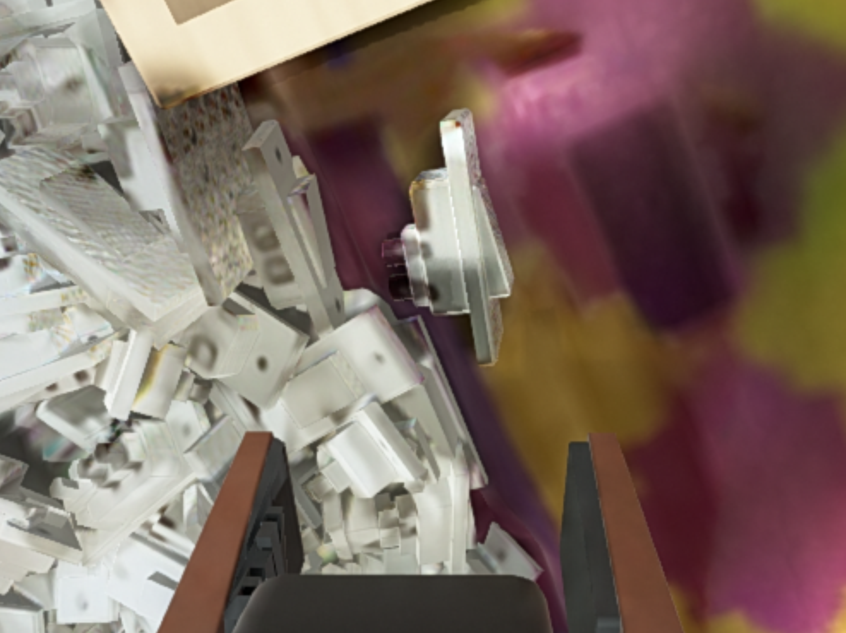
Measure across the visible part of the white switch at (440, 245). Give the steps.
Physical span ≈ 2.8 cm
Edge pixels: (383, 260), (499, 230)
Span in the image = √((499 − 383)² + (260 − 230)²) = 120 px
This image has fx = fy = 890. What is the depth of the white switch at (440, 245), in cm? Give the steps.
Depth = focal length × physical span / span in the image = 890 × 2.8 / 120 = 20.8 cm
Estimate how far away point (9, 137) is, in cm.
21.3
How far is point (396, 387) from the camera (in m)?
0.227
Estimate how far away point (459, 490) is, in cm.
24.1
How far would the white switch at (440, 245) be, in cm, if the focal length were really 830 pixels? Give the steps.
Depth = focal length × physical span / span in the image = 830 × 2.8 / 120 = 19.4 cm
